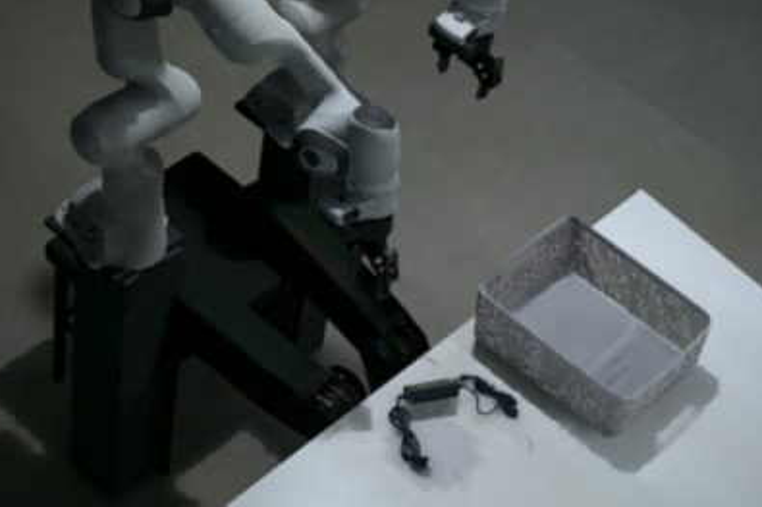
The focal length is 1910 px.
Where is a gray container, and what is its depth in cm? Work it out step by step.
Pixel: (531, 334)
Edge pixels: (538, 387), (636, 260)
Size in pixels = √((636 − 538)² + (387 − 260)²) = 160 px
True size ≈ 31.0 cm
Depth = focal length × true size / size in pixels = 1910 × 31.0 / 160 = 370.1 cm
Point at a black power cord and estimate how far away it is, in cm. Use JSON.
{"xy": [444, 386], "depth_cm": 335.5}
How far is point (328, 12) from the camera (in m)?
3.587
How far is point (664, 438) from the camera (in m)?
3.414
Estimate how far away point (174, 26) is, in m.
5.101
